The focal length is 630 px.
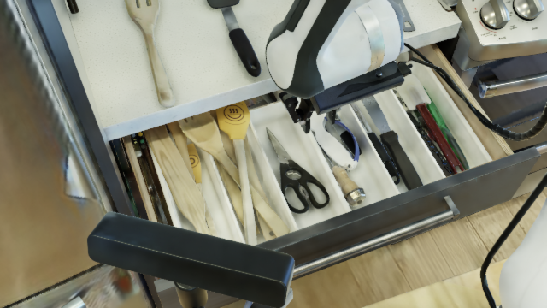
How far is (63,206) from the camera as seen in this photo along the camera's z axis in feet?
2.54

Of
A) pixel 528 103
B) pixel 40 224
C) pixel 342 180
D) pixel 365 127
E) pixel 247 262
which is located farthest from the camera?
pixel 528 103

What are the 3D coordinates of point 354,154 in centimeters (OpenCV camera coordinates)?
(15.0, 0.1, 117.2)

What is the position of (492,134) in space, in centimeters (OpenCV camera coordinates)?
(38.6, -3.4, 111.6)

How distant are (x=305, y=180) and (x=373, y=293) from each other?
811 millimetres

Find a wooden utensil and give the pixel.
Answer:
[238, 207]

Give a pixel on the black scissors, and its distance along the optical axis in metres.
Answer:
[293, 167], 1.156 metres

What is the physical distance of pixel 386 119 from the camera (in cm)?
123.4

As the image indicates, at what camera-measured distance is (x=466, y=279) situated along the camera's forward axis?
0.91 metres

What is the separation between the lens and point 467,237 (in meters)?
1.93

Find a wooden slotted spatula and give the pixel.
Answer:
(161, 85)

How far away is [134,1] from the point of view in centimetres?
117.4

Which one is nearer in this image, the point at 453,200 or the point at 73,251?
the point at 73,251

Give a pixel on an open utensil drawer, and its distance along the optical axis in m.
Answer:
[389, 213], 1.015 m

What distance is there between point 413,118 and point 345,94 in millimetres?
365

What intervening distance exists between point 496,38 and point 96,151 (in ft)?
2.40

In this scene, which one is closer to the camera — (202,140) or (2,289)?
(2,289)

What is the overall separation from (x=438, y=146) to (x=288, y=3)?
15.29 inches

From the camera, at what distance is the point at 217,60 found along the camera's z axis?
1109 millimetres

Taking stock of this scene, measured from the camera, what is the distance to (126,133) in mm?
1061

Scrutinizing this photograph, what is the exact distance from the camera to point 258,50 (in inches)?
44.22
